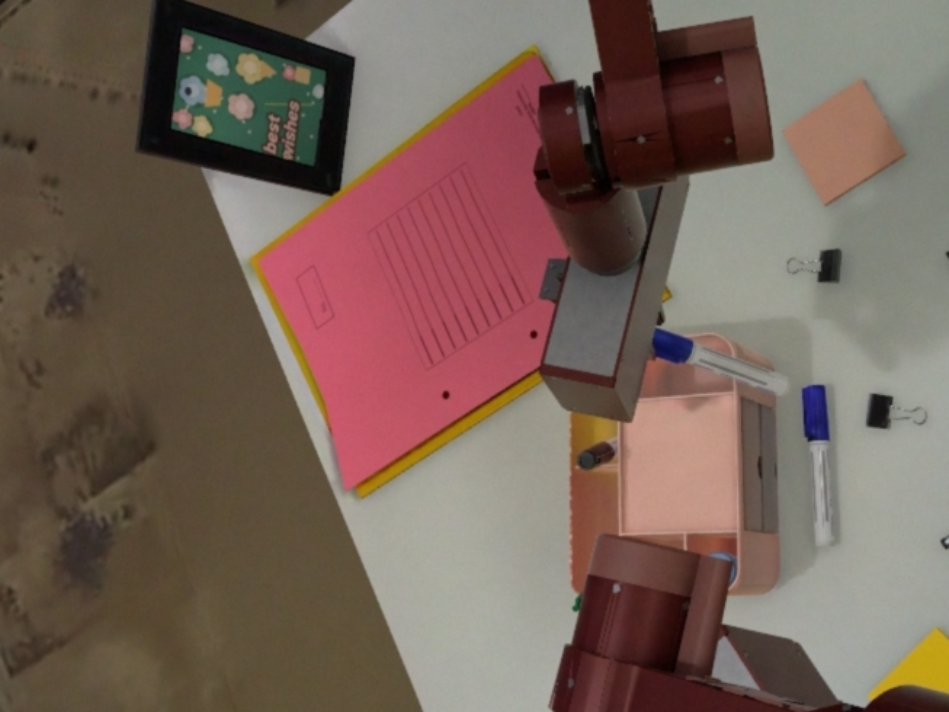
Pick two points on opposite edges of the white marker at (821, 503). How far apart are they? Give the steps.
Real size ≈ 8.2 cm
Edges: (818, 440), (824, 546)
Size in pixels = √((824 − 818)² + (546 − 440)²) = 106 px
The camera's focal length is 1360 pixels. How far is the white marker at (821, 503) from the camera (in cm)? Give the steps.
Depth = focal length × real size / size in pixels = 1360 × 8.2 / 106 = 105.2 cm
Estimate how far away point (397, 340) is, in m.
1.232
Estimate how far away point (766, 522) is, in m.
1.051
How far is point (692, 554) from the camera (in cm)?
50.9
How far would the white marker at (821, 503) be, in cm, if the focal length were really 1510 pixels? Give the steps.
Depth = focal length × real size / size in pixels = 1510 × 8.2 / 106 = 116.8 cm
